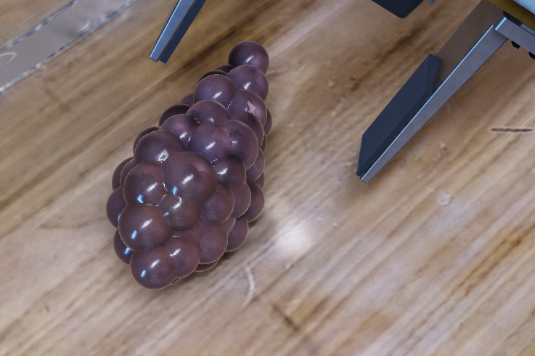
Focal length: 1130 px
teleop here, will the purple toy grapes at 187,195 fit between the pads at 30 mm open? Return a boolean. False
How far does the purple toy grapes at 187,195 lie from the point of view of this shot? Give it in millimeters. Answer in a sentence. Measured from the camera, the purple toy grapes at 187,195 is 462 mm away.
